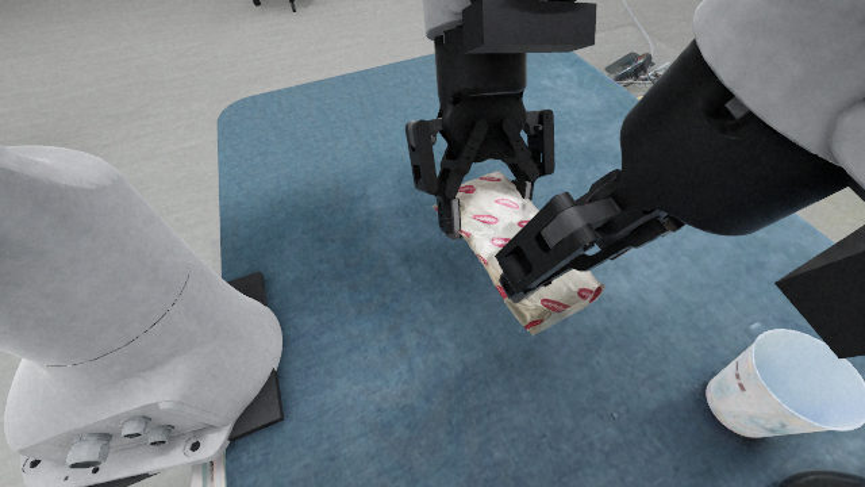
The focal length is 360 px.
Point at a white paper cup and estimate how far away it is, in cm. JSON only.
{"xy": [792, 367], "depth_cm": 30.2}
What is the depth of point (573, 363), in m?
0.355
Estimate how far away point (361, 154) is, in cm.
56.0
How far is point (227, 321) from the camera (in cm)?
30.0
